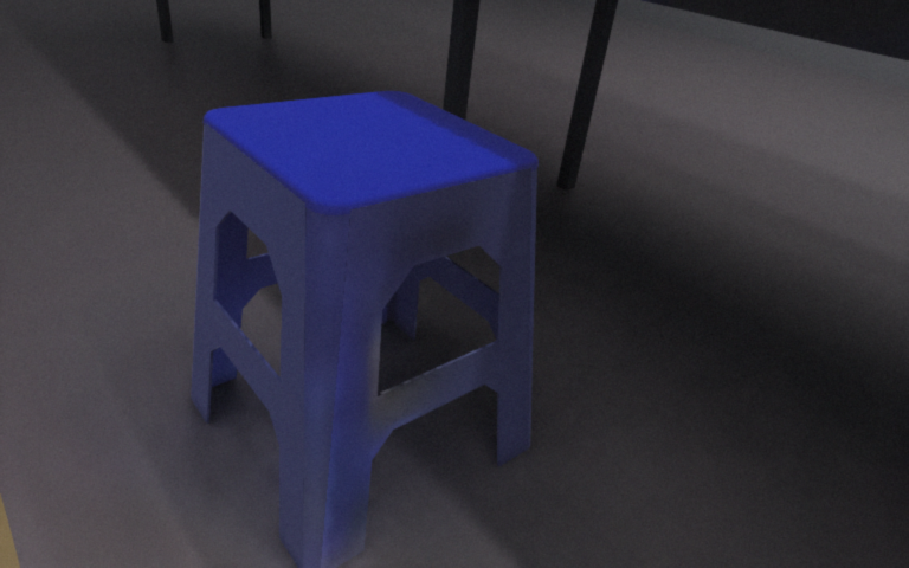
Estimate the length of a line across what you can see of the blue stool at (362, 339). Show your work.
Physical size ≈ 58.8 cm
Endpoints: (357, 554), (369, 92)
Apparent size = √((369 − 357)² + (554 − 92)²) = 462 px
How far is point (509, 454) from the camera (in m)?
0.917
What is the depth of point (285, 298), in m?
0.628
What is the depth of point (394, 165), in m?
0.639
